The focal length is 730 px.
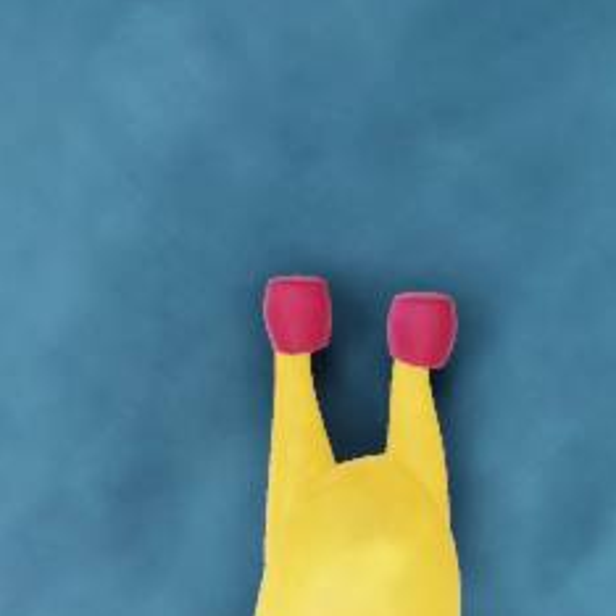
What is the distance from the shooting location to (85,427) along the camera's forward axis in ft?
0.581

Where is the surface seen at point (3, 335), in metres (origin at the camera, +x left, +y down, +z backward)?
(0.071, 0.006, -0.176)

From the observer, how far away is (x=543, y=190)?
0.165 meters

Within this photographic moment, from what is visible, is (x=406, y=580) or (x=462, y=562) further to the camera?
(x=462, y=562)

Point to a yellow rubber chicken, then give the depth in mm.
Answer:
(393, 590), 143 mm

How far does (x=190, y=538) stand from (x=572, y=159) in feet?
0.409

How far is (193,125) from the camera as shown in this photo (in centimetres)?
16.8

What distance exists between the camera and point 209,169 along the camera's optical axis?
16.9 cm

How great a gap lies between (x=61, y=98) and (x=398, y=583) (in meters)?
0.127

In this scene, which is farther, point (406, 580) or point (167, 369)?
point (167, 369)

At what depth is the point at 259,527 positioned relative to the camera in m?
0.177

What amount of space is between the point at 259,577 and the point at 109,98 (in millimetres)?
117

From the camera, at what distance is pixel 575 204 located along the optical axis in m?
0.165

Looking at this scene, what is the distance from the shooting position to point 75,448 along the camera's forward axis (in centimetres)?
17.8

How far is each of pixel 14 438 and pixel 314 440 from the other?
0.239 ft

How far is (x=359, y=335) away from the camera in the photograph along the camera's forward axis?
0.562 feet

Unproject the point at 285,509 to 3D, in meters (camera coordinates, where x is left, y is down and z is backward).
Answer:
(0.004, 0.040, -0.156)
